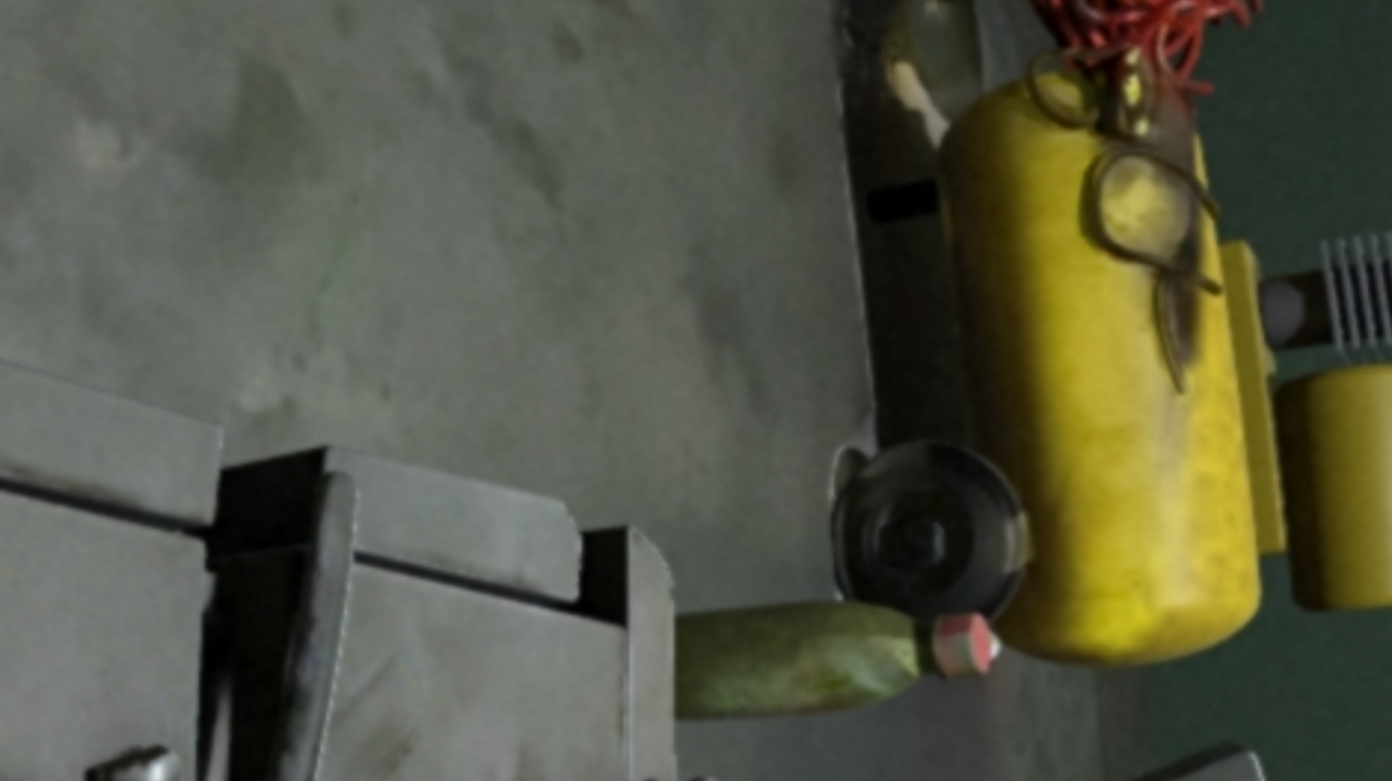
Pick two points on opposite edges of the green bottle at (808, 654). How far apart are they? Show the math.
True size: about 5.8 cm
Endpoints: (805, 599), (812, 715)
Apparent size = sqrt((812 - 805)^2 + (715 - 599)^2) = 116 px
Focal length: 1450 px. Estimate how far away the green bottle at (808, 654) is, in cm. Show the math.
Distance from the camera = focal length * true size / apparent size = 1450 * 5.8 / 116 = 72.5 cm
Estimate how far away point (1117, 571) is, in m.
1.037
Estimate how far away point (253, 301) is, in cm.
63.4
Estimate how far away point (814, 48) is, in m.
1.218
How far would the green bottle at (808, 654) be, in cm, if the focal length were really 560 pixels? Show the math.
Distance from the camera = focal length * true size / apparent size = 560 * 5.8 / 116 = 28.0 cm
